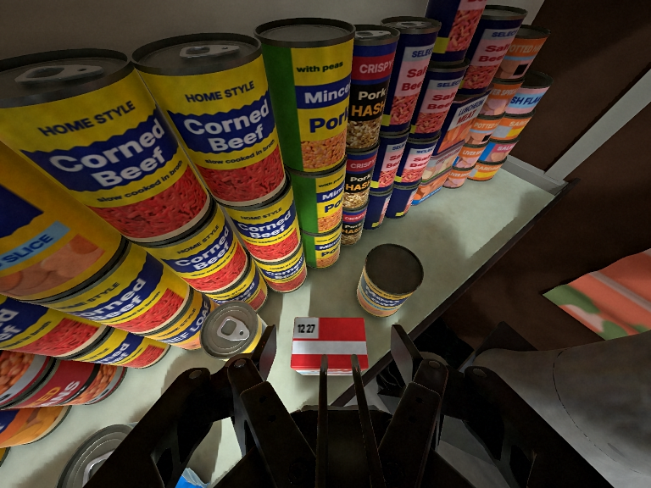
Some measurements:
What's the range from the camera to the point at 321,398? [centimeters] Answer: 6.5 cm
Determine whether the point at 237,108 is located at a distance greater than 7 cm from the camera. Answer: Yes
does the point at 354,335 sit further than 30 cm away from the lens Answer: No
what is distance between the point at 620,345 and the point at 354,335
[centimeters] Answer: 25.5 cm
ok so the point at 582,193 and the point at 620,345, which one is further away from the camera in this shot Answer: The point at 582,193
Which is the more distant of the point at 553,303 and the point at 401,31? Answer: The point at 553,303
